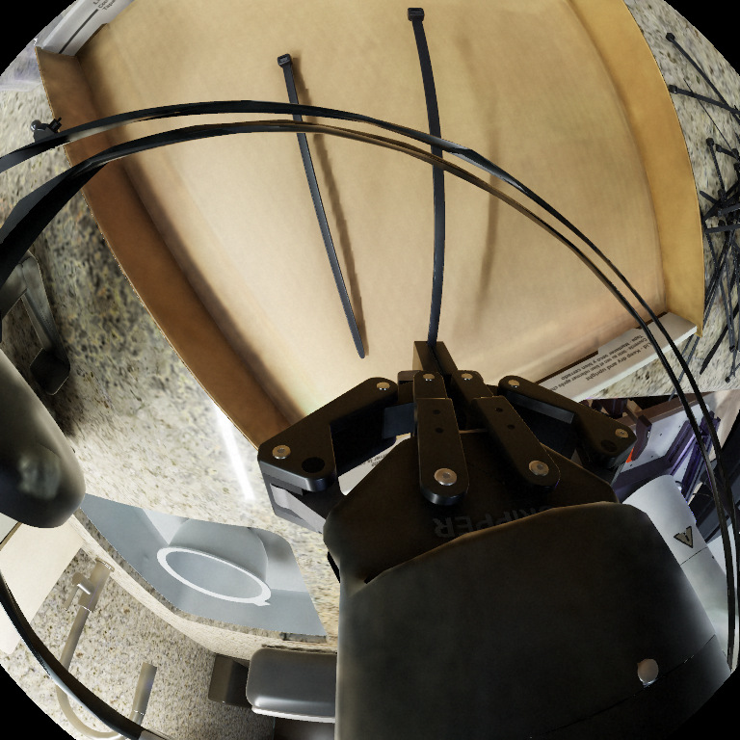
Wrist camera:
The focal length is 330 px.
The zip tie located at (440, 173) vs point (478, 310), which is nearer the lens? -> zip tie located at (440, 173)
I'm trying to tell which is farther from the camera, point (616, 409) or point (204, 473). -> point (616, 409)
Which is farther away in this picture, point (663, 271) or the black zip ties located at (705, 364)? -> black zip ties located at (705, 364)
